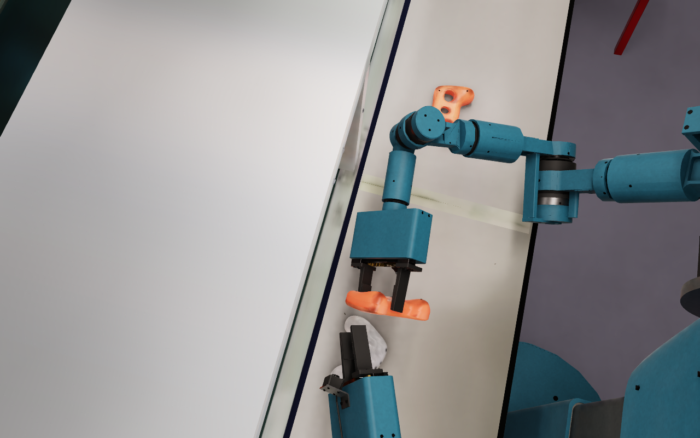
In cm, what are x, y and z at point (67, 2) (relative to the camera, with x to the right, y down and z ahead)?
(-66.0, -50.6, 146.2)

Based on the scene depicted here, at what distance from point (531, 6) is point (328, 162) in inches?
38.10

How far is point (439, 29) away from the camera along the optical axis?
1.481m

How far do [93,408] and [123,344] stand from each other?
7.3 centimetres

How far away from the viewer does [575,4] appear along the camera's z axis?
2449 mm

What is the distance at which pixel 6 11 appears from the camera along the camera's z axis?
56.91 inches

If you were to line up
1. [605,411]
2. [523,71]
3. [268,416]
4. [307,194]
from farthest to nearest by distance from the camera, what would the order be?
1. [523,71]
2. [268,416]
3. [605,411]
4. [307,194]

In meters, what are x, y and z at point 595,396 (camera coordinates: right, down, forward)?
(0.646, 0.466, 1.648)

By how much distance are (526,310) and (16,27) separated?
64.02 inches

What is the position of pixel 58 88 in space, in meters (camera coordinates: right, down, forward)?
(-0.380, -0.170, 0.815)

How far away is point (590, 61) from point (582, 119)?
26.0 cm

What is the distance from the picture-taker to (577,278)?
205.8 cm

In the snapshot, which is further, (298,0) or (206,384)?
(298,0)

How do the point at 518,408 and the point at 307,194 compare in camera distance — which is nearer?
the point at 307,194

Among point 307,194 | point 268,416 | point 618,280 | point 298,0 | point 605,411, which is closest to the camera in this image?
point 307,194

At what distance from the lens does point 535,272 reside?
2.059 meters

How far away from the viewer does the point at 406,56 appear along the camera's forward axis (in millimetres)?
1451

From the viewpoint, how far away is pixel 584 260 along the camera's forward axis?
2.081 metres

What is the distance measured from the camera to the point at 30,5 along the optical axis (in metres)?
1.454

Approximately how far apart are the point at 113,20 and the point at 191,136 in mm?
213

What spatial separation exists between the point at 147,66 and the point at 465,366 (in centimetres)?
78.9

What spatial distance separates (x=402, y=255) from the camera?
3.296 feet

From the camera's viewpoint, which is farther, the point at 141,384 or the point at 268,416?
the point at 268,416
